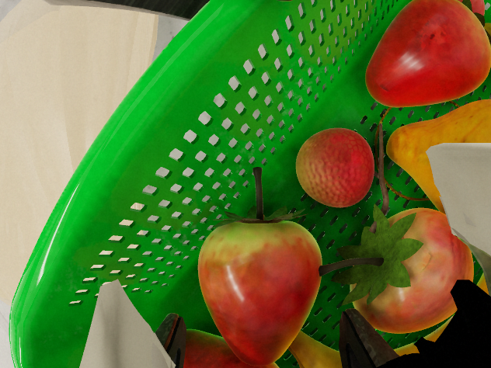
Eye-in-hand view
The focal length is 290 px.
Estimate how far the red fake strawberry at (430,67) sits to the left or right of the gripper tips.
1. 8.1 centimetres to the right
2. 8.1 centimetres to the left
Answer: 1
Please estimate how far the spot at pixel (215,29) lies ahead of the gripper tips along its pointing axis.
1. 2.6 centimetres
2. 1.4 centimetres
Answer: 2
From the wrist camera's point of view, how high or low is the small red fake fruit at (328,171) relative to the gripper's aim?
1. 4.7 centimetres down
2. 4.7 centimetres up
Answer: 2
Do I correct left or right to get aligned with the small red fake fruit at (328,171)?
1. left
2. right
Answer: 2
The spot at pixel (142,176) sits on which side of the fingers, left or right?
1. left
2. right
Answer: 1
Along the line the hand is pointing, how far ahead of the fingertips does the small red fake fruit at (328,171) lie?
1. 1.0 centimetres
2. 2.0 centimetres
3. 4.1 centimetres
4. 0.5 centimetres
Answer: 3
how much left or right till im lined up with the spot at pixel (215,29)
Report lengths in centimeters.
Answer: 1.5 centimetres to the left
